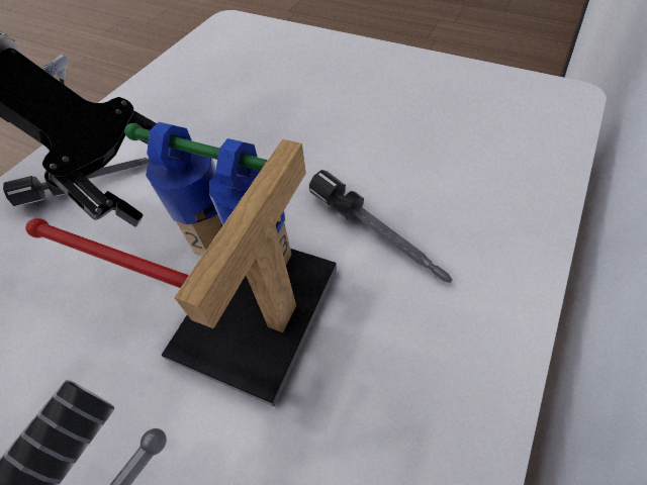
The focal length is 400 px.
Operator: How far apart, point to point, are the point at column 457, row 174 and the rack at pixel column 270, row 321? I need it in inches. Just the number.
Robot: 10
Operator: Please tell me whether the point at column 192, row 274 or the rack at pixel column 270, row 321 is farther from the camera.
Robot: rack at pixel column 270, row 321
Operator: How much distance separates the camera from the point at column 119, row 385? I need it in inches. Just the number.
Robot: 13
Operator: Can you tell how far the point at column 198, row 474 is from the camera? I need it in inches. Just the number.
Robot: 11
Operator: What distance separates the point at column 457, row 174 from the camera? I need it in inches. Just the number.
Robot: 17
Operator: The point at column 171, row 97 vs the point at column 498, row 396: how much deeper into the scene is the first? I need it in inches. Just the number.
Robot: 10
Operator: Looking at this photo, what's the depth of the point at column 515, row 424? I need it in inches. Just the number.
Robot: 11
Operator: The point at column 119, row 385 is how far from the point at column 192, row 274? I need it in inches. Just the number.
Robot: 7
